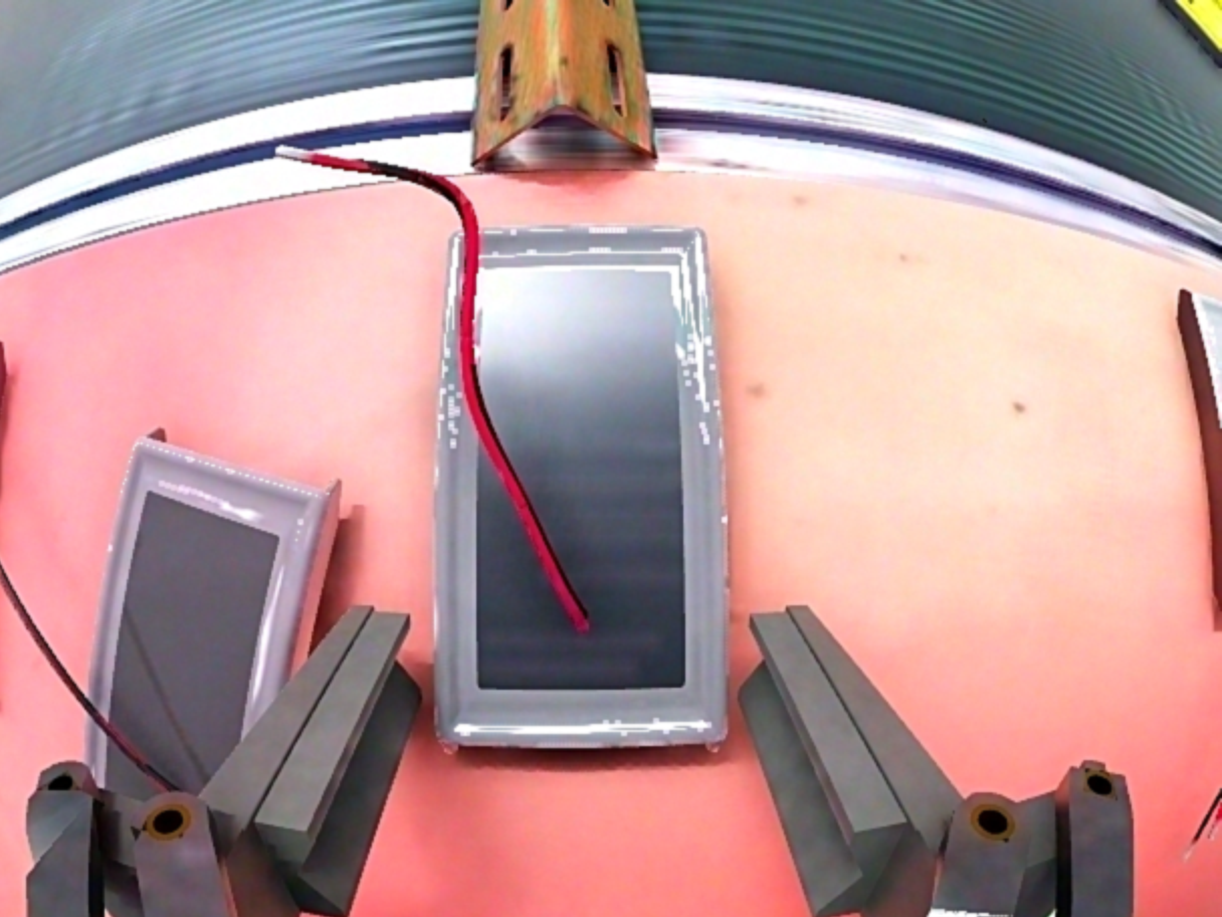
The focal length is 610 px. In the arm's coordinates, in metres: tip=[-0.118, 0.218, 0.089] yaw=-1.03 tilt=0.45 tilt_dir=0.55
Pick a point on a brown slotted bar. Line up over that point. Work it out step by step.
Brown slotted bar: pixel (551, 55)
Where the gripper would land: (579, 638)
Gap right in the image ~ -0.007 m
Gap up in the image ~ 0.140 m
Image right, in the arm's axes = (cos(yaw), sin(yaw)) = (cos(-1.03), sin(-1.03)) = (0.515, -0.857)
Image up, in the arm's axes = (-sin(yaw), cos(yaw)) = (0.857, 0.515)
Move = gap right * image right + gap up * image up = -0.007 * (0.515, -0.857) + 0.140 * (0.857, 0.515) = (0.116, 0.078) m
Goal = tip + move = (-0.118, 0.218) + (0.116, 0.078) = (-0.002, 0.296) m
Distance to move = sqrt(0.116**2 + 0.078**2) = 0.140 m
Lined up before the move (within 0.02 m)? 0.140 >= 0.02, so no
